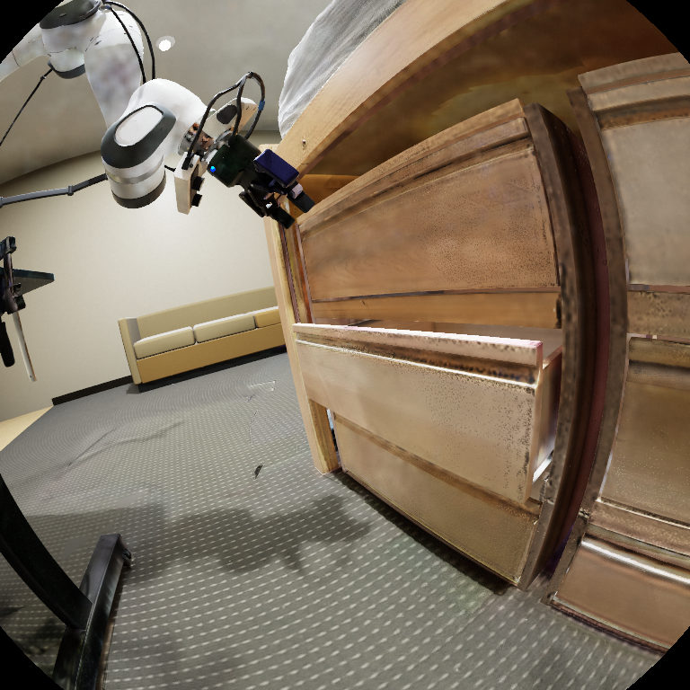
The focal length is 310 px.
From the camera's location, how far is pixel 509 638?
0.934ft

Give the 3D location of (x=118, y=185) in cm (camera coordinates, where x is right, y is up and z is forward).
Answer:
(-32.9, 23.1, 31.6)

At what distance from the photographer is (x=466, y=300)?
388mm

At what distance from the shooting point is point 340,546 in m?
0.61

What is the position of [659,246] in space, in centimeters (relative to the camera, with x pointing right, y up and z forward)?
(29.0, 9.0, 16.4)

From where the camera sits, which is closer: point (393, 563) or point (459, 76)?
point (459, 76)

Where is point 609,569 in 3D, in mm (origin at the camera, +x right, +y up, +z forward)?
(367, -311, 226)

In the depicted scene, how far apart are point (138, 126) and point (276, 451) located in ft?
3.60

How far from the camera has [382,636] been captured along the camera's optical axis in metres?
0.36

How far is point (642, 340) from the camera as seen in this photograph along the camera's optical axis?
0.20 meters

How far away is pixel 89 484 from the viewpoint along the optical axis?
89.8cm

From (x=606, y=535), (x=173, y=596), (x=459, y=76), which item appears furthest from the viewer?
(x=173, y=596)

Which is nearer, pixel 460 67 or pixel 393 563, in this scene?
pixel 460 67

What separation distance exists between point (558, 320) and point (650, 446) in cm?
18.4

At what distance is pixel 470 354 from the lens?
32.5 centimetres

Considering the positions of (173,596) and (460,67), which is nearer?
(460,67)

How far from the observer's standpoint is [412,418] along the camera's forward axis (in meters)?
0.44

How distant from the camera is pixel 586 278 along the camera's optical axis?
27.6 centimetres

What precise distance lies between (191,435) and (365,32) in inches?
63.44

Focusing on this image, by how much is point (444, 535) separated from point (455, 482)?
162 mm

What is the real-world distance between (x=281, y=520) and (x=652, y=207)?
938 millimetres

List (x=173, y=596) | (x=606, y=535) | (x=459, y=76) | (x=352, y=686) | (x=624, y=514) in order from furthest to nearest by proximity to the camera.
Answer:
(x=173, y=596) > (x=459, y=76) > (x=352, y=686) > (x=606, y=535) > (x=624, y=514)

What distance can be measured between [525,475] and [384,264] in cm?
39.3
